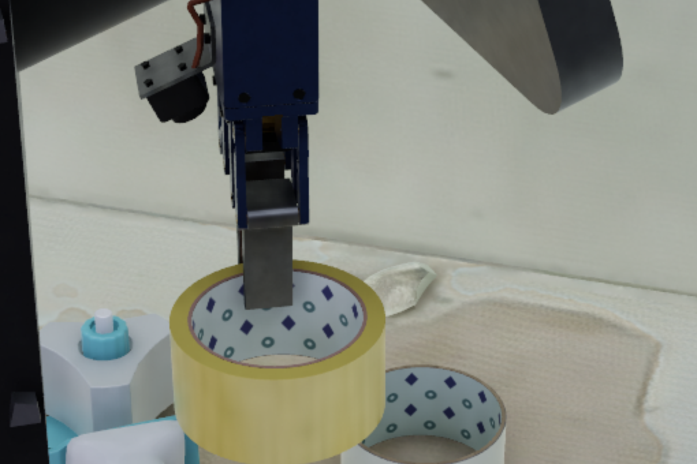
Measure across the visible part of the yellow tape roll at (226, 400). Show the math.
Physical size ≈ 9.4 cm
Edge pixels: (172, 370), (385, 356)
Apparent size = sqrt((385 - 172)^2 + (370 - 356)^2) = 213 px
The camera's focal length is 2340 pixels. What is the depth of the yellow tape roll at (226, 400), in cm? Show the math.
Distance from the camera = focal length * physical size / apparent size = 2340 * 9.4 / 213 = 103.3 cm
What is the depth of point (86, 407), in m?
1.159
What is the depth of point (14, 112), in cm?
43.2
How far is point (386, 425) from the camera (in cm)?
119.3
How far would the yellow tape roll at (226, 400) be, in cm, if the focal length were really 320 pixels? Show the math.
Distance from the camera = focal length * physical size / apparent size = 320 * 9.4 / 213 = 14.1 cm
